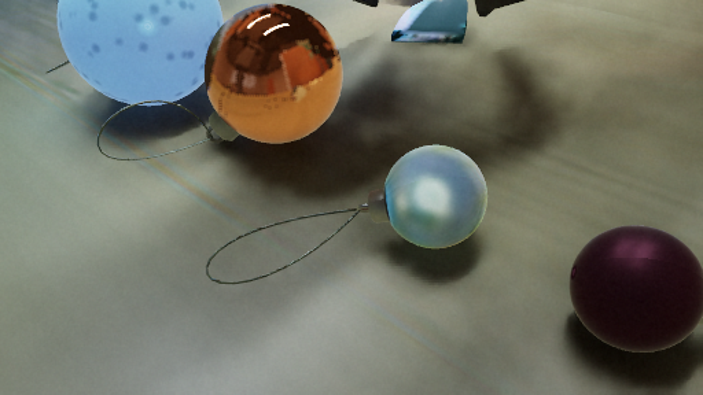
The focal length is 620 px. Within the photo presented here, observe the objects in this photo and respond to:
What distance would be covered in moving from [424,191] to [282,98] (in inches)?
2.44

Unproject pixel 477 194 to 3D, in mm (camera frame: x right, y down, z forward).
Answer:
(31, -1, 156)

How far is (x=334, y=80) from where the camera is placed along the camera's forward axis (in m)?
0.201

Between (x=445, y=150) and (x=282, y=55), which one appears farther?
(x=282, y=55)

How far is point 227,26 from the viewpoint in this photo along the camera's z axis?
0.197 metres

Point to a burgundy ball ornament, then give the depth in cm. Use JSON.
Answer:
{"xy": [608, 279], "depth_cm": 12.8}

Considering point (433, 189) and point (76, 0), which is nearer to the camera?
point (433, 189)

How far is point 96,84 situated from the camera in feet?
0.731

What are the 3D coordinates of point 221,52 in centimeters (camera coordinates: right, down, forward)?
(-4.0, -4.5, 19.3)

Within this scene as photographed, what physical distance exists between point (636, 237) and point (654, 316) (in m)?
0.016

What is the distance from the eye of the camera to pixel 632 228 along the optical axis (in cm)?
13.4

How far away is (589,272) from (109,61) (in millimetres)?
166

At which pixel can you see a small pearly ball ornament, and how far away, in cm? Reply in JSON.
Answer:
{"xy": [451, 195], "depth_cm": 15.3}

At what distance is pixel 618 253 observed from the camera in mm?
129

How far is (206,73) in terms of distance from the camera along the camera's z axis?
0.659ft

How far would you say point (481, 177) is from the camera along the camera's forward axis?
0.525 feet

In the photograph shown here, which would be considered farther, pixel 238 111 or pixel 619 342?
pixel 238 111

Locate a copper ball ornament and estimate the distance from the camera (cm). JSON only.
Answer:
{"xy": [256, 77], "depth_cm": 18.9}

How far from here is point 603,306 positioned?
0.421 feet

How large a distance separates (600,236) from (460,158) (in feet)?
0.129
